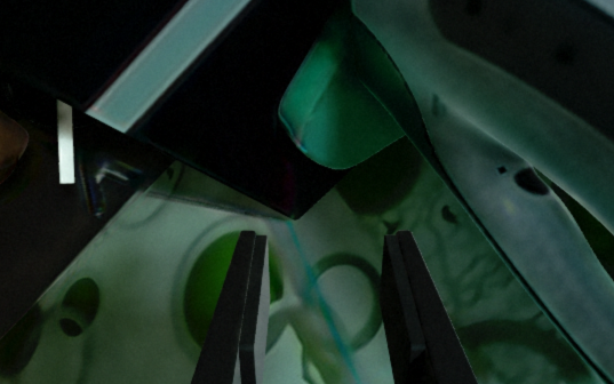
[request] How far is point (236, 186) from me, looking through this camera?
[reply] 12.6 in
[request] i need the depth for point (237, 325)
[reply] 4.3 in
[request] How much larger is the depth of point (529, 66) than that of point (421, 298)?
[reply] 1.3 in
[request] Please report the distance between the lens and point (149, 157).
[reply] 17.0 in
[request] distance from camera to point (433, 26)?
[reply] 7.2 in
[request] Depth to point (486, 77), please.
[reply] 6.6 in
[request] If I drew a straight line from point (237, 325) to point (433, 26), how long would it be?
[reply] 4.9 in
